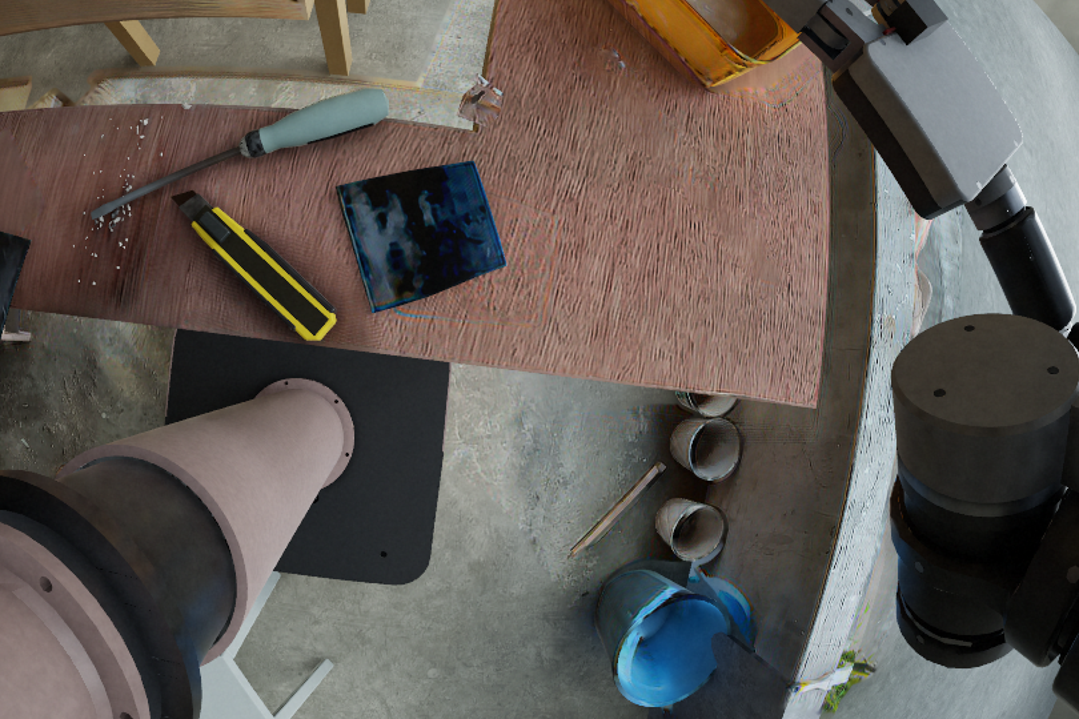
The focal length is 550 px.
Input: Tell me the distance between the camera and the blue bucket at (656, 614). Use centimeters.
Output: 126 cm.
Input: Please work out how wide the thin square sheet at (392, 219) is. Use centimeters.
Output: 10 cm.
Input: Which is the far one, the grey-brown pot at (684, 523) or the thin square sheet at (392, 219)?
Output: The grey-brown pot.
